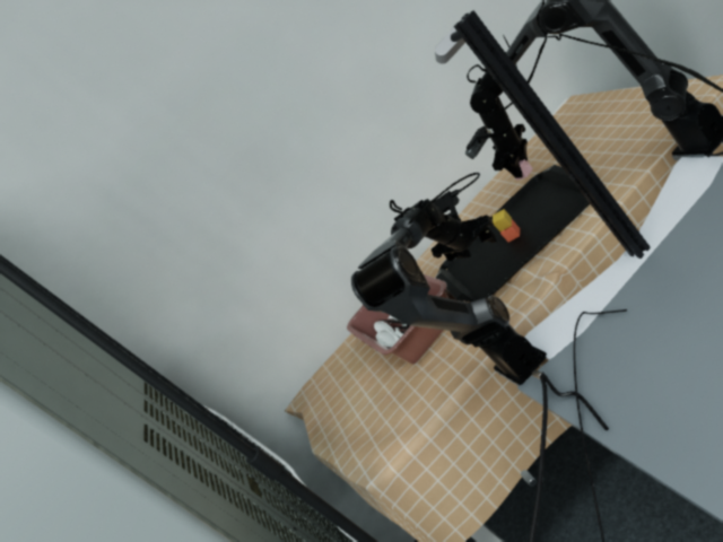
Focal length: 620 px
- In this picture, how far from the camera is the spot at x=568, y=116?
- ~6.0 feet
- Is the spot at x=145, y=235 more distant from the camera than 4 feet?
- yes
- Tell which is farther away: the spot at x=674, y=375 or the spot at x=139, y=102.
- the spot at x=139, y=102
- In terms of depth, which comes first from the camera: the spot at x=188, y=541 or the spot at x=397, y=63?
- the spot at x=188, y=541
- What distance is the spot at x=635, y=108 from the camera at?
- ~5.2 feet
